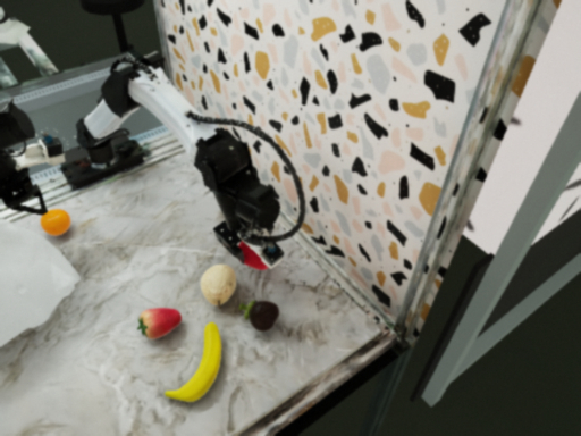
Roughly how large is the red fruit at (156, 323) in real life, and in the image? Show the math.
Real size ≈ 7.4 cm
Opposite edges: (139, 323), (180, 323)
Size in the image = 180 - 139 = 41 px
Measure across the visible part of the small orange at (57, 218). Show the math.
Real size ≈ 6.0 cm
Opposite edges: (45, 232), (65, 211)
Size in the image = √((65 - 45)² + (232 - 211)²) = 29 px
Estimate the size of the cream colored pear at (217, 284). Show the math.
Real size ≈ 7.7 cm
Opposite edges: (206, 298), (231, 268)
Size in the image = √((231 - 206)² + (298 - 268)²) = 39 px
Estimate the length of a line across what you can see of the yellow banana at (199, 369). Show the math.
Real size ≈ 12.9 cm
Opposite edges: (181, 400), (220, 337)
Size in the image = √((220 - 181)² + (400 - 337)²) = 74 px
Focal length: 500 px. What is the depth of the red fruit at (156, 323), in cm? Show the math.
Depth = focal length · real size / size in the image = 500 · 7.4 / 41 = 90.2 cm
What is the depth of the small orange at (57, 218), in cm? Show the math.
Depth = focal length · real size / size in the image = 500 · 6.0 / 29 = 103.4 cm
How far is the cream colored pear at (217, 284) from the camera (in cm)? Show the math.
Depth = focal length · real size / size in the image = 500 · 7.7 / 39 = 98.7 cm
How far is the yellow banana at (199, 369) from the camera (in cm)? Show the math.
Depth = focal length · real size / size in the image = 500 · 12.9 / 74 = 87.2 cm
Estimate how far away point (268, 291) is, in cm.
102.3
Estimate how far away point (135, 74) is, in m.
0.859
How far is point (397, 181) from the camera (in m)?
0.851
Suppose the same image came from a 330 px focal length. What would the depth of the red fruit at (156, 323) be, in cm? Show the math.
Depth = focal length · real size / size in the image = 330 · 7.4 / 41 = 59.6 cm
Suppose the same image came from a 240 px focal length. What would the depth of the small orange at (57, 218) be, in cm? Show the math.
Depth = focal length · real size / size in the image = 240 · 6.0 / 29 = 49.7 cm
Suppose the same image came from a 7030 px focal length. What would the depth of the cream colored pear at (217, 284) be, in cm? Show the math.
Depth = focal length · real size / size in the image = 7030 · 7.7 / 39 = 1388.0 cm
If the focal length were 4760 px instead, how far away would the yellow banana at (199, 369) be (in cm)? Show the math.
Depth = focal length · real size / size in the image = 4760 · 12.9 / 74 = 829.8 cm
